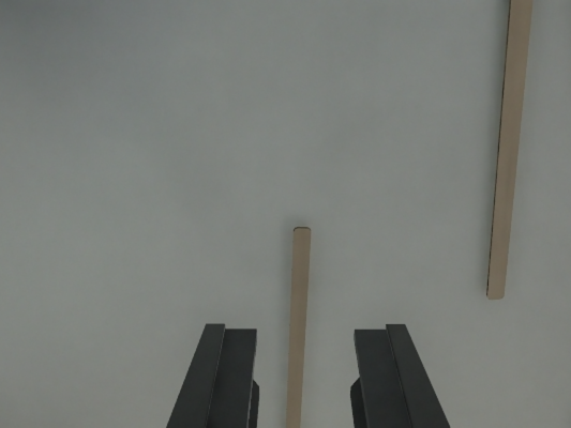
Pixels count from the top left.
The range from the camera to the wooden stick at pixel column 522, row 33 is 12.7 cm.
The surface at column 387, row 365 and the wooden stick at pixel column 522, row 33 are 8.8 cm apart.
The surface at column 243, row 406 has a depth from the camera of 9.9 cm.
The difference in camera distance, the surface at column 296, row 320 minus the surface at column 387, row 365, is 5.8 cm.
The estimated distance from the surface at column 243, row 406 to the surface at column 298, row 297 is 6.5 cm.
